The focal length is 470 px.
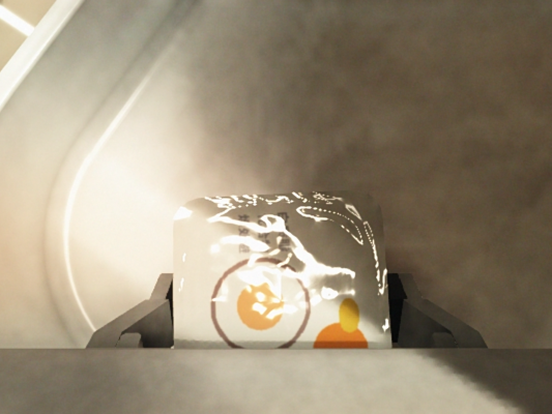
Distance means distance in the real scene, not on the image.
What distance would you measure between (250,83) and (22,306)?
0.422ft

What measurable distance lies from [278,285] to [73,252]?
0.356 feet

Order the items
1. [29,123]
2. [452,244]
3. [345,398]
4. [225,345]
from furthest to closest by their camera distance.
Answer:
[452,244], [29,123], [225,345], [345,398]

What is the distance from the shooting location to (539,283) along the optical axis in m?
0.195

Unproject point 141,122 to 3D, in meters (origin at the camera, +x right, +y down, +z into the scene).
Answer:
(-0.060, -0.038, 0.210)

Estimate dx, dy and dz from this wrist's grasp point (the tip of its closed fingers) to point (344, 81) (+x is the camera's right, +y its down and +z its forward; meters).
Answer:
(0.027, -0.085, 0.042)

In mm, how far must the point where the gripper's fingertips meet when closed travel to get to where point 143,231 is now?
72

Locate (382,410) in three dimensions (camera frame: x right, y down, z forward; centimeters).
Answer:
(2.2, 4.3, 9.8)

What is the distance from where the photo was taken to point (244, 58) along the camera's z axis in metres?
0.213

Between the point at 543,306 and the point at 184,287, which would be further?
the point at 543,306

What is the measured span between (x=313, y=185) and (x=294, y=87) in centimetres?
4.6

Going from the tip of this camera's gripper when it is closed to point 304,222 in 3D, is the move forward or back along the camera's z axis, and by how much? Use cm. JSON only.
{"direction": "back", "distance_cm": 2.6}

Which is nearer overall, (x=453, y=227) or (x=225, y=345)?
(x=225, y=345)

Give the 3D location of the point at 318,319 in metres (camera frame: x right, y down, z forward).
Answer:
(0.012, 0.033, 0.137)

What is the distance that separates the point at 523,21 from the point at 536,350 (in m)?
0.162

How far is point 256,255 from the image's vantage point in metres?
0.140

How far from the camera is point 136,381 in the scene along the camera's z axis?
0.106 m

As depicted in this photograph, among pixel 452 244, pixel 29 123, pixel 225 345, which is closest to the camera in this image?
pixel 225 345

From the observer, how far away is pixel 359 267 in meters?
0.139

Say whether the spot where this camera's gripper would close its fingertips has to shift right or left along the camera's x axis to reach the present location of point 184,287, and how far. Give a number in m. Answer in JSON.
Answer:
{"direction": "left", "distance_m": 0.031}

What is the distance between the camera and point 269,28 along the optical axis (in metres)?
0.214

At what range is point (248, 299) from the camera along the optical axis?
0.453ft

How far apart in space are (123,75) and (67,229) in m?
0.071

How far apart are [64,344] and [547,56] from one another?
0.784ft

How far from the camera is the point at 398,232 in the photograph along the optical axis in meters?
0.200

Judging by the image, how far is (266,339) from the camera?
0.136 m
